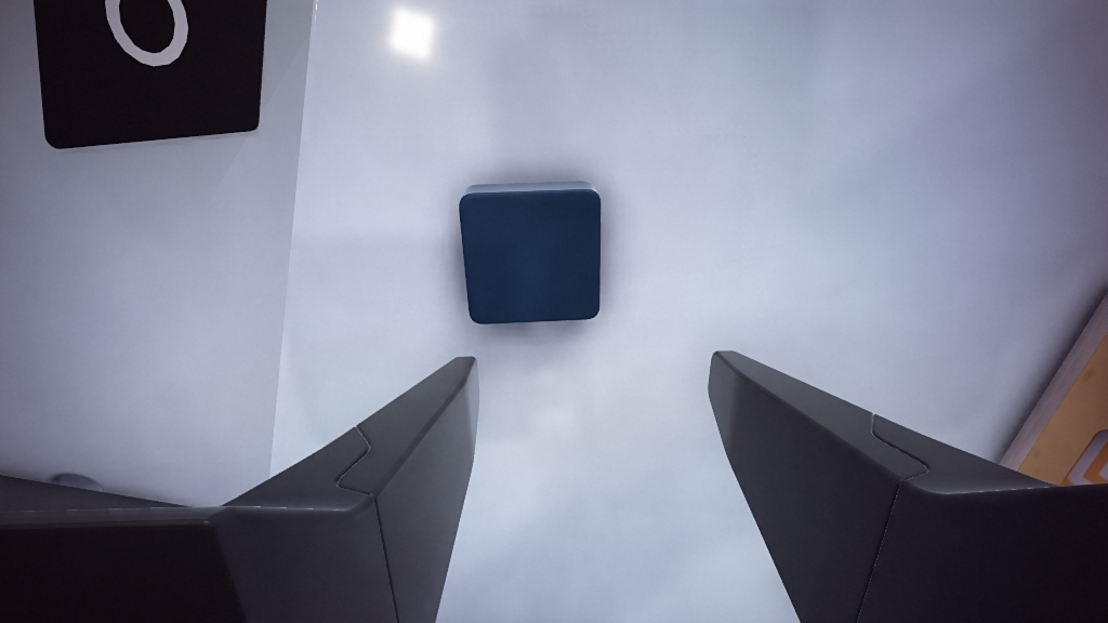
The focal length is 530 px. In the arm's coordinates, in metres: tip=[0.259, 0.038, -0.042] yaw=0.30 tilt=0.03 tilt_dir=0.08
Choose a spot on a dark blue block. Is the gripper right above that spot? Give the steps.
Dark blue block: pixel (552, 236)
Where the gripper would land: (578, 311)
Error right in the image: about -0.007 m
Error up in the image: about 0.025 m
Image right, in the arm's axes = (cos(yaw), sin(yaw)) = (cos(0.30), sin(0.30)) = (0.955, 0.296)
Image up, in the arm's axes = (-sin(yaw), cos(yaw)) = (-0.296, 0.955)
Move = error right * image right + error up * image up = -0.007 * (0.955, 0.296) + 0.025 * (-0.296, 0.955) = (-0.014, 0.022) m
Goal = tip + move = (0.259, 0.038) + (-0.014, 0.022) = (0.245, 0.060) m
Length of the move = sqrt((-0.014)^2 + 0.022^2) = 0.026 m
Lined up (within 0.02 m)? 0.026 >= 0.02, so no
